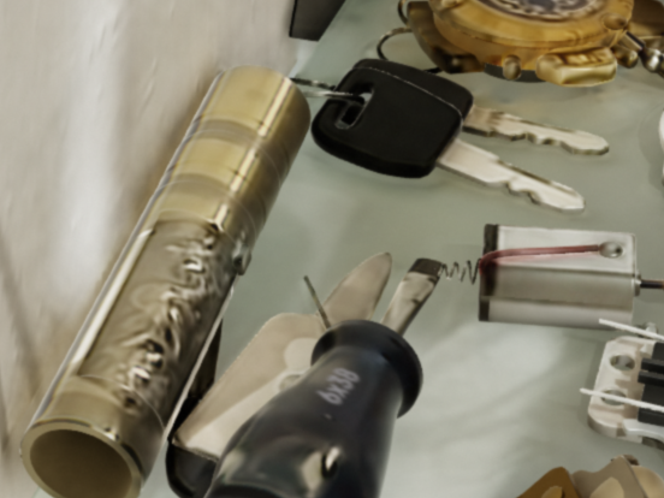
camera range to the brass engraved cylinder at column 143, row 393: 35.2 cm
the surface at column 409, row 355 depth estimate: 36.4 cm
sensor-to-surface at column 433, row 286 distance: 39.5 cm
